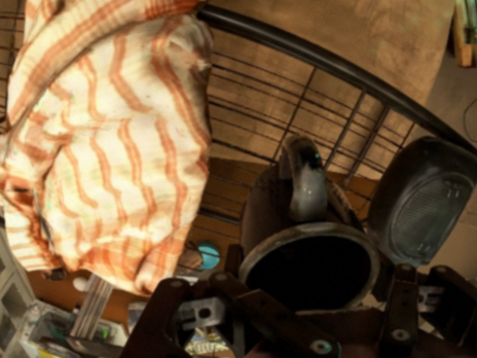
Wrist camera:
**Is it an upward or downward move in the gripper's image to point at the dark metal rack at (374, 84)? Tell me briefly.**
In the picture, up.

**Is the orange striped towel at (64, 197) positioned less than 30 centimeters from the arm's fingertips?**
Yep.

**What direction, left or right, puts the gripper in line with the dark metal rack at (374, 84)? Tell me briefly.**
I'm going with right.

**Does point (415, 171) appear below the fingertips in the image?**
Nope.

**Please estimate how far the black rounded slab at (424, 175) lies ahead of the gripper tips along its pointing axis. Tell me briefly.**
3.9 centimeters from the fingertips.

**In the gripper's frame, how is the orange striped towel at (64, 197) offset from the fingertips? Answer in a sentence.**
Move the gripper 20.1 centimeters to the left, 2.1 centimeters up and 6.2 centimeters forward.

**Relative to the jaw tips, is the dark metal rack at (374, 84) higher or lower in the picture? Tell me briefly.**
The dark metal rack at (374, 84) is higher in the picture.

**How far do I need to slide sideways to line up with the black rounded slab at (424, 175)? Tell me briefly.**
About 11.5 centimeters to the right, I think.

